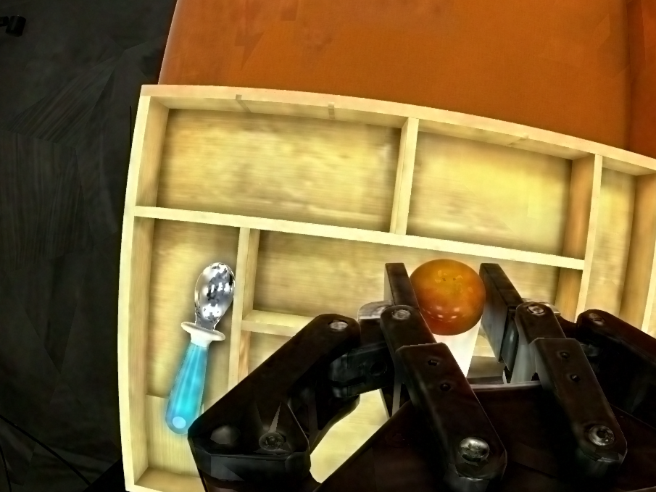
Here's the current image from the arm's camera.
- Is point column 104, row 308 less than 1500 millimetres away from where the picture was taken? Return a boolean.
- True
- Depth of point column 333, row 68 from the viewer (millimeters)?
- Approx. 425 millimetres.
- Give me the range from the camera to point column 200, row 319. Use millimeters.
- Approx. 306 millimetres.
